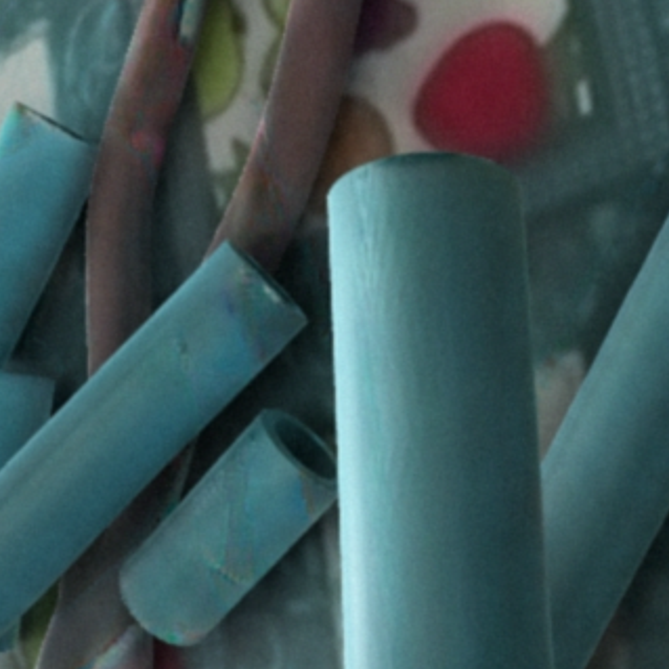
(1) please estimate depth for the brown handled pliers at [141, 103]
[inches] Leave out the unit.
Solution: 8.7
(2) Now determine: the surface at [340, 451] or the surface at [9, 162], which is farther from the camera?
Solution: surface at [9, 162]
(3) By how much does the camera's distance to the surface at [477, 76] exceed its distance to the surface at [342, 309] (inches)? Leave out the unit.
Solution: 3.6
(4) For this image, determine the depth of the surface at [95, 288]. [inches] Leave out the unit.
Solution: 8.6
(5) Tell me the distance from the camera to the surface at [378, 143]. [inches] Leave out the unit.
Solution: 7.9
(6) How far are the surface at [95, 288] and the brown handled pliers at [141, 103] from each other (inches)? Leave out the unit.
Solution: 1.6
